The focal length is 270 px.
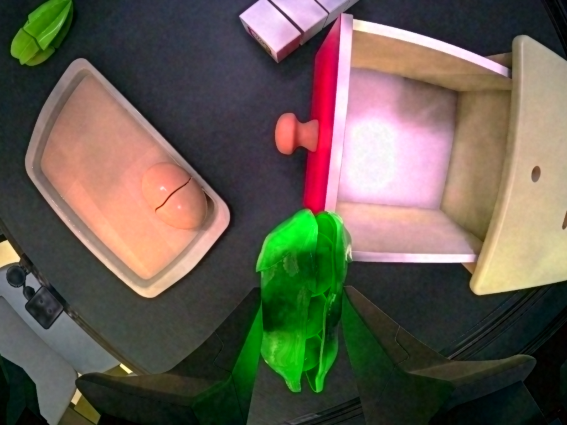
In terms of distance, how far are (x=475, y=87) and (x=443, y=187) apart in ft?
0.299

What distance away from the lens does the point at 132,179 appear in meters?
0.219

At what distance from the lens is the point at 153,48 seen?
18.1 cm

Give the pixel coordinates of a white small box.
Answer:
(268, 20)

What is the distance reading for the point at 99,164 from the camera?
0.213 m

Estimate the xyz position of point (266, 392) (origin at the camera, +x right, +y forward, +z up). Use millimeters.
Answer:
(-25, 328, -257)

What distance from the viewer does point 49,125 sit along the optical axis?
193mm

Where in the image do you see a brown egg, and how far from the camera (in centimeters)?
(180, 212), 18.6 centimeters

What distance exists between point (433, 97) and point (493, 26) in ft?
0.407

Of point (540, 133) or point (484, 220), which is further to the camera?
point (484, 220)

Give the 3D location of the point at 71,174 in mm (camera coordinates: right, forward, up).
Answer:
(-215, 216, 39)

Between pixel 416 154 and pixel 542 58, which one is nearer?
pixel 542 58

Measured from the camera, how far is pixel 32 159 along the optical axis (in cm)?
19.9

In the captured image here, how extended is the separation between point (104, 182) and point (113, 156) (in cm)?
2.8

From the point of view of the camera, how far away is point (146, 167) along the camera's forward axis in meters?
0.215

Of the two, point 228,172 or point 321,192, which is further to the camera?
point 228,172

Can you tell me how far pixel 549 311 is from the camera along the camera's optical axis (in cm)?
29.5

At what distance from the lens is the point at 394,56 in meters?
0.124

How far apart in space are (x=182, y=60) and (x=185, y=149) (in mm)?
76
